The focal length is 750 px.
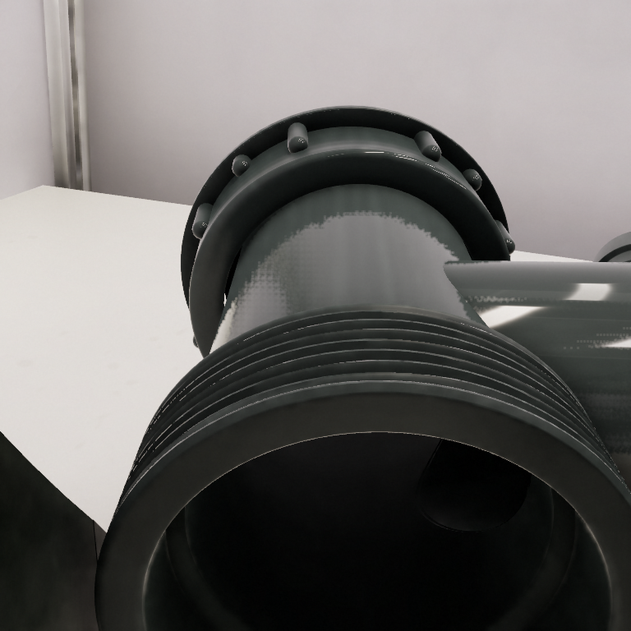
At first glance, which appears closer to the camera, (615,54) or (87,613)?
(87,613)

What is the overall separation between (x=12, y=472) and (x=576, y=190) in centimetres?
44.2

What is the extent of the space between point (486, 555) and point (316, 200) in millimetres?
63

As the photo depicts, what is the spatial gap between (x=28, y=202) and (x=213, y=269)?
0.338m

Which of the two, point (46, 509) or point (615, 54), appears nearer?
point (46, 509)

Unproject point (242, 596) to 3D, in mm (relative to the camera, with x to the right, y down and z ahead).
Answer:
(-10, 37, 100)

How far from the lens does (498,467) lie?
13.0 cm

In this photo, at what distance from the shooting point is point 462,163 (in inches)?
5.95

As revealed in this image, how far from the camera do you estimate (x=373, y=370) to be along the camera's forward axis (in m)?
0.068

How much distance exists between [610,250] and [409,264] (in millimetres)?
69

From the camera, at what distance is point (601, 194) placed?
453 millimetres

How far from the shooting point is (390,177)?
0.441ft

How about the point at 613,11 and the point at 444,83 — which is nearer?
the point at 613,11

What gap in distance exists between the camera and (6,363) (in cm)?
25.5

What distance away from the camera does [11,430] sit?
21.8cm

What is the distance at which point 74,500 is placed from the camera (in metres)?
0.190

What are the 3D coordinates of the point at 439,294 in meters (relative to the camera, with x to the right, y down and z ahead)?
(0.016, -0.003, 0.096)
